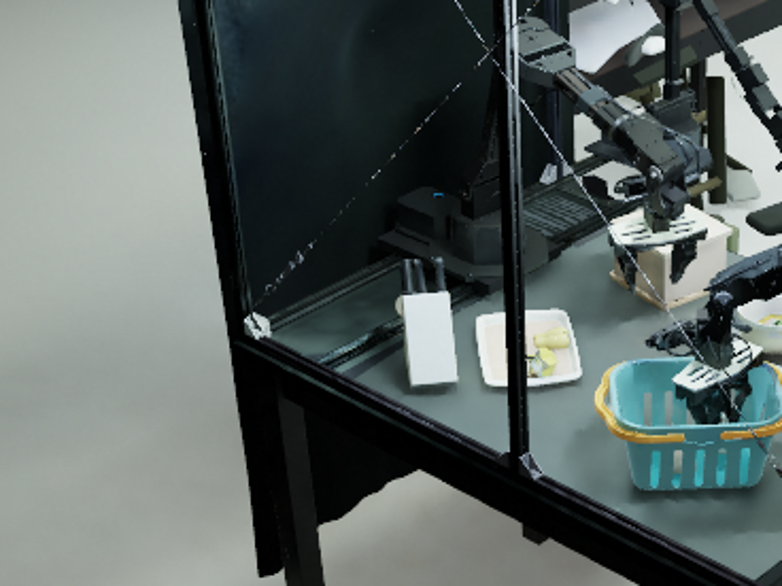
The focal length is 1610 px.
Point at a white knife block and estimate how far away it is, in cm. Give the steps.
Pixel: (438, 366)
Edge pixels: (424, 293), (433, 387)
Span in the image = sqrt((433 - 424)**2 + (387 - 293)**2) = 94 px
Real span ~ 14.4 cm
Distance from the camera = focal length * real span / span in the image = 1610 * 14.4 / 94 = 246.6 cm
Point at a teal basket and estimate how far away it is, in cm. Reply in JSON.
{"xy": [749, 461], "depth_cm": 222.3}
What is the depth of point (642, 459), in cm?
221.2
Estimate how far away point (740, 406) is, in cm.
226.6
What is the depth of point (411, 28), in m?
2.769
